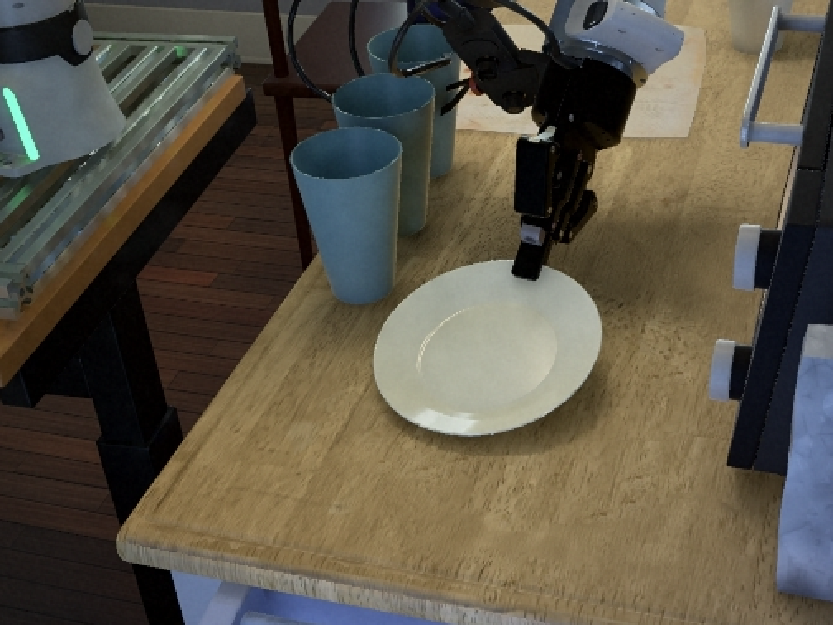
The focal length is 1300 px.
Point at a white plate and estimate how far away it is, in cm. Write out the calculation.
Position in the image: (447, 344)
Endpoints: (375, 347), (599, 347)
Size in pixels = 599 − 375 = 224 px
Real size ≈ 17.0 cm
Distance from the camera = focal length × real size ÷ size in pixels = 1300 × 17.0 ÷ 224 = 98.7 cm
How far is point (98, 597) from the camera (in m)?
2.07
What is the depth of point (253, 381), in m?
0.99
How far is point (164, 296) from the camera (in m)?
2.77
